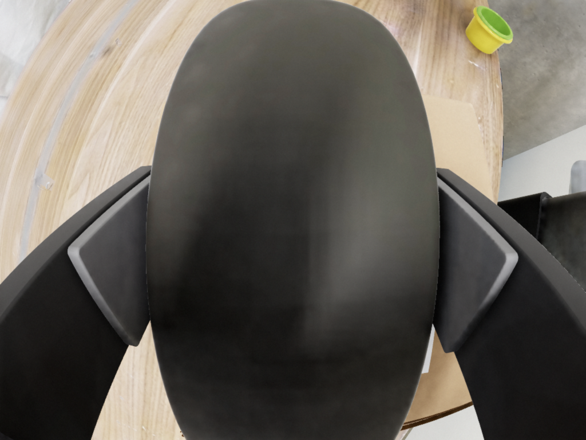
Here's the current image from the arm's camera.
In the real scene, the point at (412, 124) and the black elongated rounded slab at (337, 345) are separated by 4.7 cm, point to point.
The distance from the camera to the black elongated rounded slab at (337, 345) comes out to 4.2 cm.
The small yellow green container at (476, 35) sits 17.2 cm from the camera.
